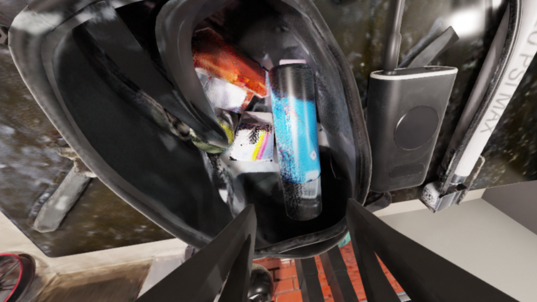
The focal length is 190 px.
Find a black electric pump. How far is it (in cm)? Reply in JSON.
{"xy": [405, 154], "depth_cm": 20.1}
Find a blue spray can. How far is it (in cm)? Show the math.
Location: (299, 85)
Opposite edges: (289, 63), (307, 220)
Span in the image = sqrt((307 - 289)^2 + (220 - 63)^2) = 158 px
Real span ≈ 11.9 cm
Distance = focal length * real span / span in the image = 190 * 11.9 / 158 = 14.3 cm
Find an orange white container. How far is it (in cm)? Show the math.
Location: (225, 92)
Opposite edges: (205, 92), (236, 46)
Span in the image = sqrt((236 - 205)^2 + (92 - 46)^2) = 55 px
Real span ≈ 4.3 cm
Distance = focal length * real span / span in the image = 190 * 4.3 / 55 = 14.9 cm
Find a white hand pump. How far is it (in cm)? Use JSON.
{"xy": [534, 12], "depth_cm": 16.2}
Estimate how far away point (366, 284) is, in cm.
8.2
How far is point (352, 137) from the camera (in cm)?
12.4
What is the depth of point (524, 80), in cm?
23.9
